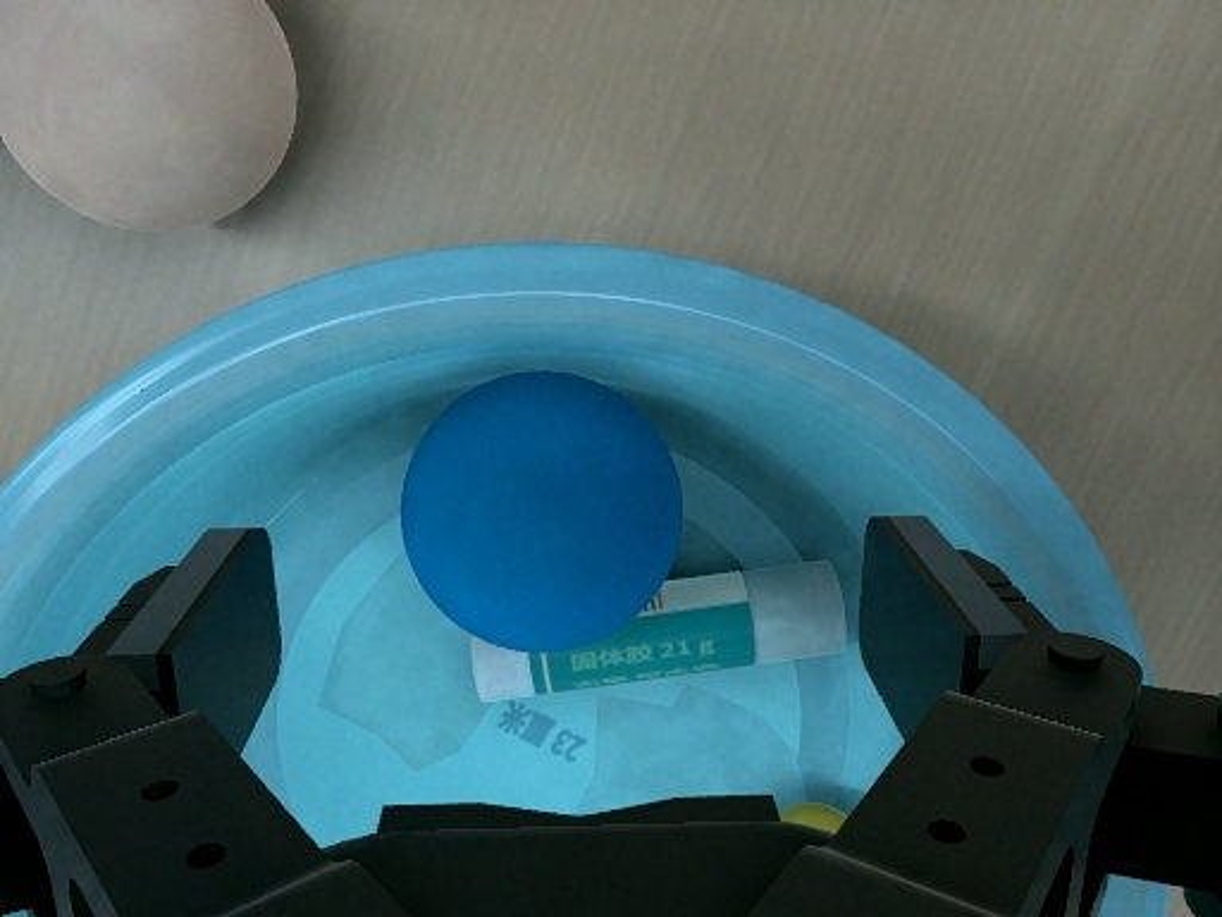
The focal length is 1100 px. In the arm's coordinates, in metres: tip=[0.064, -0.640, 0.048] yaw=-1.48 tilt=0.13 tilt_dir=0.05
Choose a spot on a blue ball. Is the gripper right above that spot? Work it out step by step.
Blue ball: at (514, 540)
Spot straight below the gripper: (568, 480)
Error right in the picture ≈ -0.011 m
Error up in the picture ≈ -0.011 m
Picture right, in the arm's axes = (cos(yaw), sin(yaw)) = (cos(-1.48), sin(-1.48)) = (0.091, -0.996)
Picture up, in the arm's axes = (-sin(yaw), cos(yaw)) = (0.996, 0.091)
Move = error right × picture right + error up × picture up = -0.011 × (0.091, -0.996) + (-0.011) × (0.996, 0.091) = (-0.012, 0.010) m
New position = tip + move = (0.064, -0.640) + (-0.012, 0.010) = (0.052, -0.630) m
Distance to move = √((-0.012)² + 0.010²) = 0.016 m
Lined up (within 0.02 m)? 0.016 < 0.02, so yes
